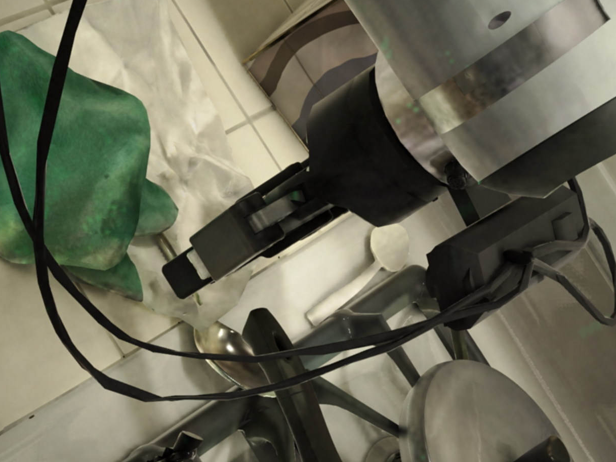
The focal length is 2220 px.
Question: Please tell me the depth of the point at [319, 136] as seen from the camera. I need it in meters.
Answer: Approximately 1.12 meters.

Question: Please tell me the depth of the white spoon @ [389, 245] as seen from the camera. I need it in meters.
Answer: Approximately 1.42 meters.

Question: Please tell me the depth of the point at [396, 442] as seen from the camera. I need it in meters.
Answer: Approximately 1.36 meters.

Question: Please tell me the depth of the point at [221, 139] as seen from the camera. I need it in meters.
Answer: Approximately 1.31 meters.

Question: Please tell me the depth of the point at [209, 209] as seen from the camera. I need it in meters.
Answer: Approximately 1.27 meters.

Question: Please tell me the depth of the point at [594, 113] as seen from the camera. I need it in meters.
Answer: Approximately 0.95 meters.

